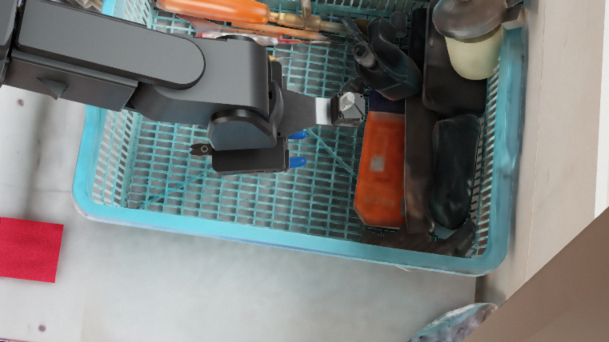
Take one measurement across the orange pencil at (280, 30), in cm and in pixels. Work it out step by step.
Real size ~ 10.1 cm
Endpoints: (231, 22), (327, 38)
Size in pixels = sqrt((327 - 231)**2 + (38 - 22)**2) = 97 px
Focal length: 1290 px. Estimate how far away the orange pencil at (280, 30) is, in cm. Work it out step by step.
Depth = focal length * real size / size in pixels = 1290 * 10.1 / 97 = 134.3 cm
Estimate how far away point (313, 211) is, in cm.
130.3
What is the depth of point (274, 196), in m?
1.30
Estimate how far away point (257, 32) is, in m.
1.34
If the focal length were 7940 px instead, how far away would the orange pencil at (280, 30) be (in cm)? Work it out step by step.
Depth = focal length * real size / size in pixels = 7940 * 10.1 / 97 = 826.7 cm
